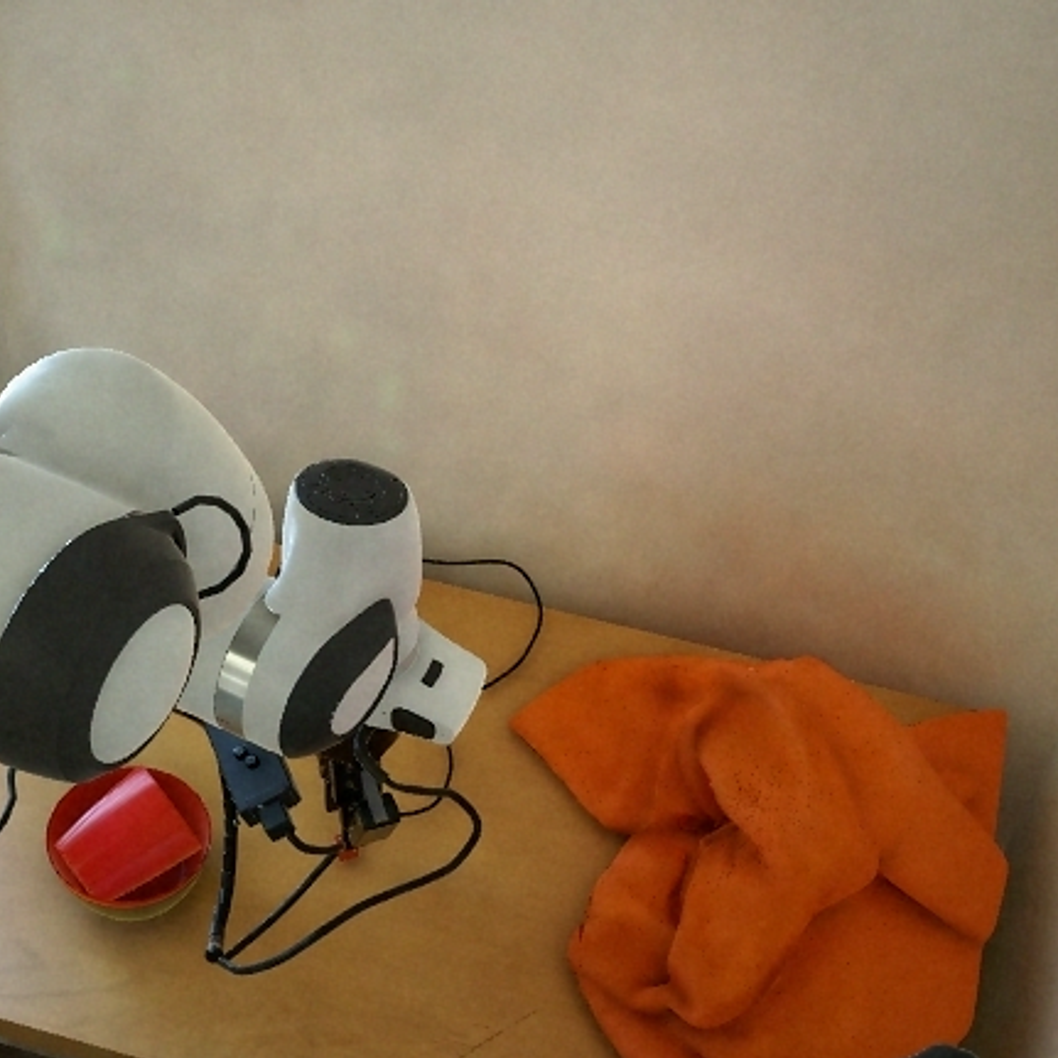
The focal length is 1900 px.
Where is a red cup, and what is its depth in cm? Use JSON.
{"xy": [114, 848], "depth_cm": 133.3}
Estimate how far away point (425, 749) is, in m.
1.492
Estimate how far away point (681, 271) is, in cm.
135.0
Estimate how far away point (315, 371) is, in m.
1.527
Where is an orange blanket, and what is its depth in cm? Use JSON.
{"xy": [767, 992], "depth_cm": 127.4}
